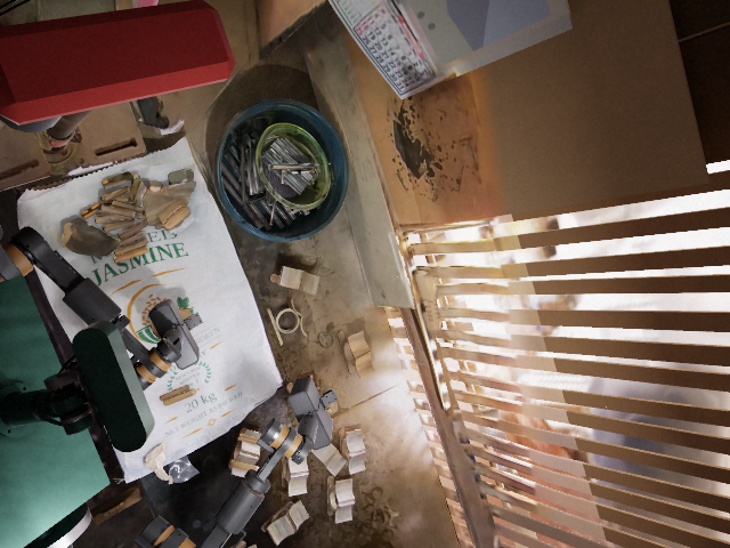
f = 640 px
From where the picture was taken, the blue plastic tub @ (x=338, y=187) is about 1.73 m away.
From where the picture was taken, the spot at (x=175, y=159) is about 1.54 m away.
The spot at (x=428, y=308) sits 1.72 m from the camera.
The distance from the camera to the spot at (x=250, y=400) comes out to 1.63 m.
The distance between the lens and the spot at (x=179, y=105) is 1.58 m.
